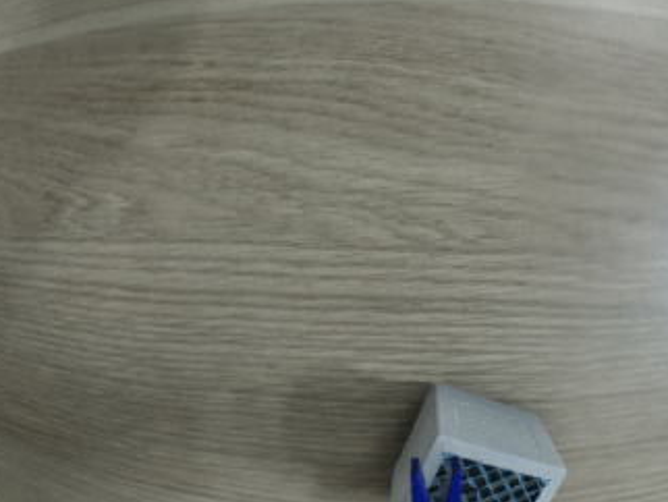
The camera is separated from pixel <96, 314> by 17.4cm.
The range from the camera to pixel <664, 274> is 13.3cm.
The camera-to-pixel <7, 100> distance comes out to 17.6cm.
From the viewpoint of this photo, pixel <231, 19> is 15.3cm away.
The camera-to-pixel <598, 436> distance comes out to 14.3cm.
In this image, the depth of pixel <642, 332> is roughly 13.7cm.
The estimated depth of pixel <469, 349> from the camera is 14.9cm.
